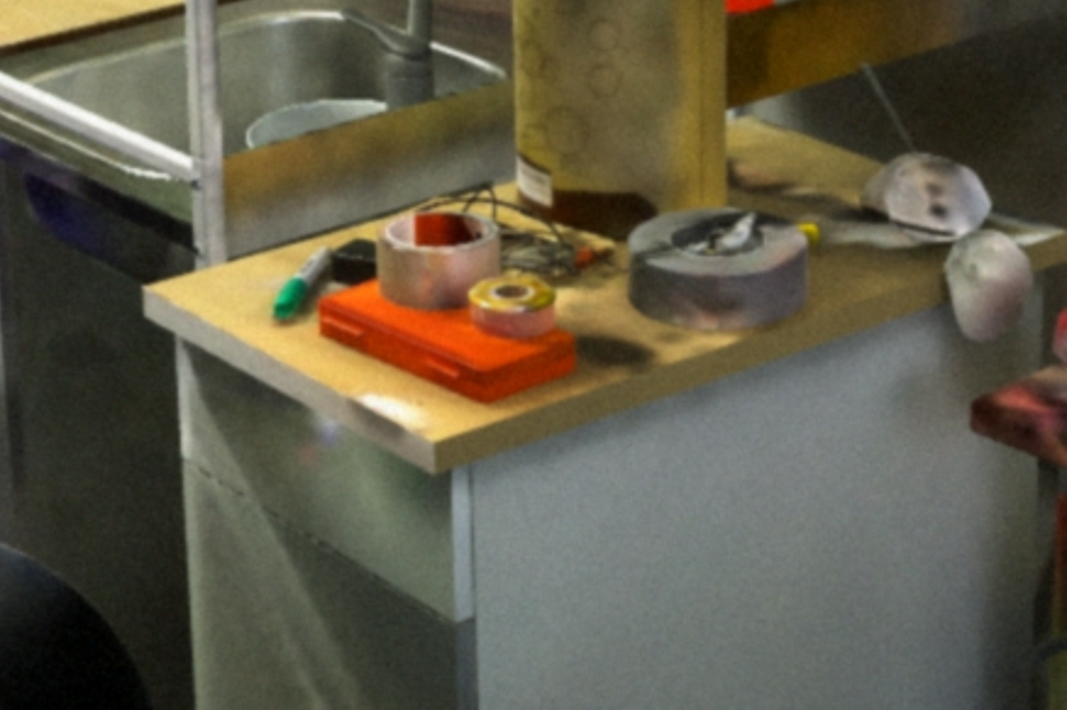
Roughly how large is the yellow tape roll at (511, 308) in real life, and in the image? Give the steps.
True size ≈ 6.2 cm
Opposite edges: (471, 307), (553, 307)
Size in the image = 553 - 471 = 82 px
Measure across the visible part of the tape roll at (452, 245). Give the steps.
True size ≈ 9.3 cm
Opposite edges: (378, 261), (499, 261)
Size in the image = 499 - 378 = 121 px
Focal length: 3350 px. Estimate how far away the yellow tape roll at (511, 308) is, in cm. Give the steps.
Depth = focal length × true size / size in the image = 3350 × 6.2 / 82 = 253.3 cm
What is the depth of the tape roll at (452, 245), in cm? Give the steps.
Depth = focal length × true size / size in the image = 3350 × 9.3 / 121 = 257.5 cm
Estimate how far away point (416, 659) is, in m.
2.536
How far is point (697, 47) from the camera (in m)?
2.747
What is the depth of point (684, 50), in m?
2.739
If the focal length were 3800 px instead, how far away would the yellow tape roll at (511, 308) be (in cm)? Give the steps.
Depth = focal length × true size / size in the image = 3800 × 6.2 / 82 = 287.3 cm
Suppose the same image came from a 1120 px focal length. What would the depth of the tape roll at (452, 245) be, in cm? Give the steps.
Depth = focal length × true size / size in the image = 1120 × 9.3 / 121 = 86.1 cm
